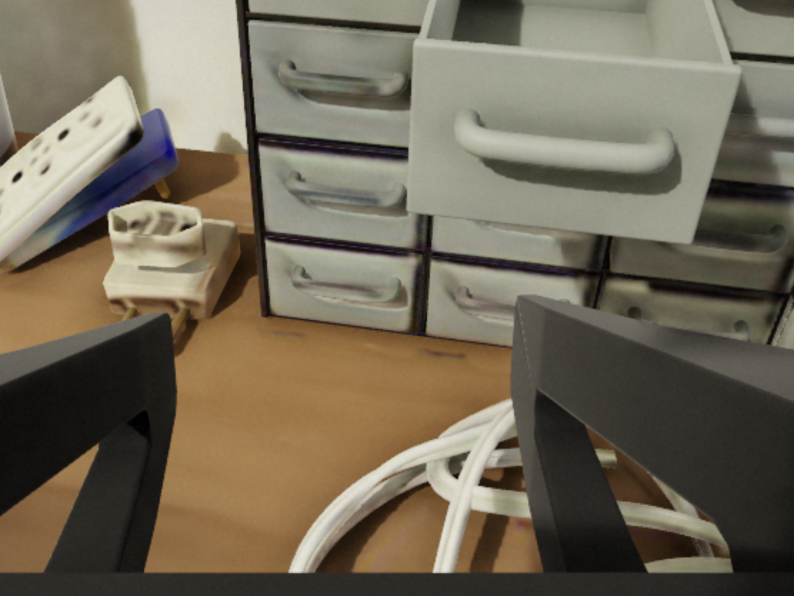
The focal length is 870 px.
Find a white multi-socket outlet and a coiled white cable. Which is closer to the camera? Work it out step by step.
White multi-socket outlet: pixel (107, 129), depth ~ 32.1 cm
Coiled white cable: pixel (479, 442), depth ~ 23.3 cm
Depths: 23.3 < 32.1
Closer: coiled white cable
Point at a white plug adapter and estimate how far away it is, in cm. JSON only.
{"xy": [147, 275], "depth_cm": 30.0}
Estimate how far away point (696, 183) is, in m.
0.149
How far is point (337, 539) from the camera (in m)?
0.232
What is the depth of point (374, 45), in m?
0.235
